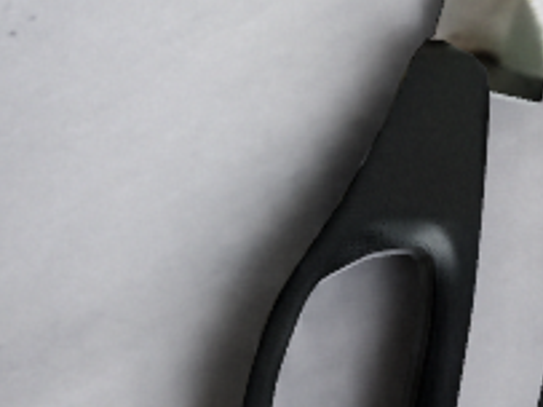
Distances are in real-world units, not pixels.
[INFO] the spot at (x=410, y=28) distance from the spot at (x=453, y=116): 1.9 cm.
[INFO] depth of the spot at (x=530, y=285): 16.2 cm.
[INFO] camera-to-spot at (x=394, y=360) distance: 15.9 cm.
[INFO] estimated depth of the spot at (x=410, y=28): 16.5 cm.
